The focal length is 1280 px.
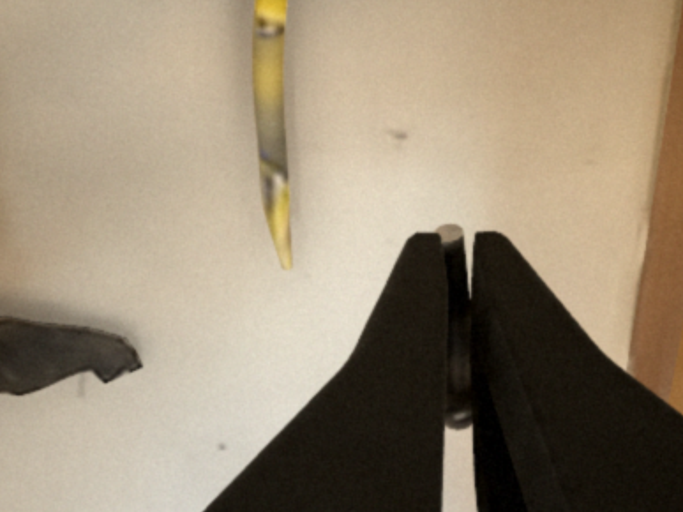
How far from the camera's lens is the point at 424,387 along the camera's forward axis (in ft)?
0.312

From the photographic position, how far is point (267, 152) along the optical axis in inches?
7.62

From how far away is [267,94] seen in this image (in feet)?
0.611

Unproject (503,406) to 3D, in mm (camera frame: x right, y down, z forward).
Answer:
(14, 13, 107)

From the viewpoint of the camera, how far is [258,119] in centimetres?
19.0

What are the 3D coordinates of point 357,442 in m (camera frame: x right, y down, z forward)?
(0.001, 0.013, 0.087)

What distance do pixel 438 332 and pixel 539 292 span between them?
1.3 cm

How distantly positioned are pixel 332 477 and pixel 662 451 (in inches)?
0.87

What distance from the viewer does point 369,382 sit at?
96mm

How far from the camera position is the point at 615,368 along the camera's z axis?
3.86 inches

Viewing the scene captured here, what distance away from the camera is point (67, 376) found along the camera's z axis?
240mm

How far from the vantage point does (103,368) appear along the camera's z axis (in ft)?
0.781

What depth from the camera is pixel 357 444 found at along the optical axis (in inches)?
3.42

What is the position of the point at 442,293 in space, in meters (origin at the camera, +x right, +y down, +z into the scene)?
(0.009, 0.003, 0.114)
